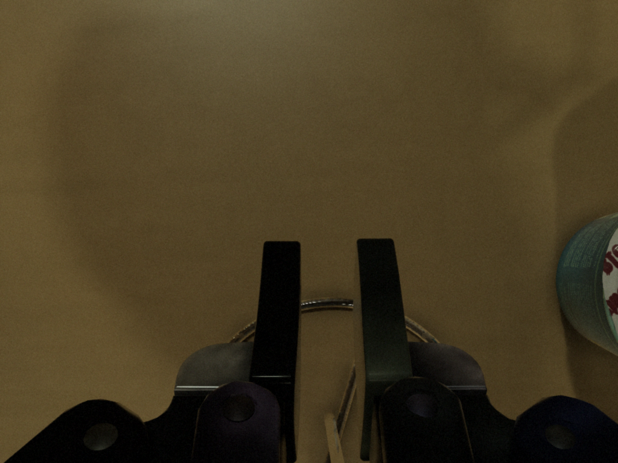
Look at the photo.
Give an estimate of the distance between the metal holder @ <337, 457> and point <462, 420>.
Options: 21 centimetres | 33 centimetres | 8 centimetres | 13 centimetres
21 centimetres
Compute the norm of the vector from point <446, 38> to point <505, 394>.
Options: 19 centimetres | 12 centimetres
19 centimetres
In this photo, does the metal holder @ <337, 457> lie less than 50 centimetres from the point the shot was taken from?
Options: No | Yes
Yes
What's the distance to point <505, 394> from the camera position?
Options: 19 centimetres | 38 centimetres
38 centimetres
What is the depth value of point <446, 38>?
Options: 14 centimetres | 9 centimetres | 39 centimetres | 24 centimetres
39 centimetres
Along the viewing direction, how far away is point <192, 418>?
Options: 81 centimetres | 11 centimetres | 21 centimetres | 41 centimetres
11 centimetres
